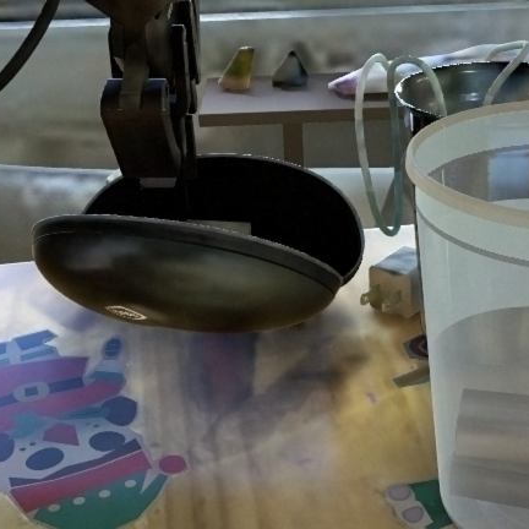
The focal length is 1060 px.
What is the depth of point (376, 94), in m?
1.98
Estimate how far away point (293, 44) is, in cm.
211.7
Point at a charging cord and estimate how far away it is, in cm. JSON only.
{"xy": [396, 153], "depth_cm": 51.6}
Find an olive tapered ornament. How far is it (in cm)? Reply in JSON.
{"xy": [238, 64], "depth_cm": 201.6}
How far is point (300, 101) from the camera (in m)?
1.96
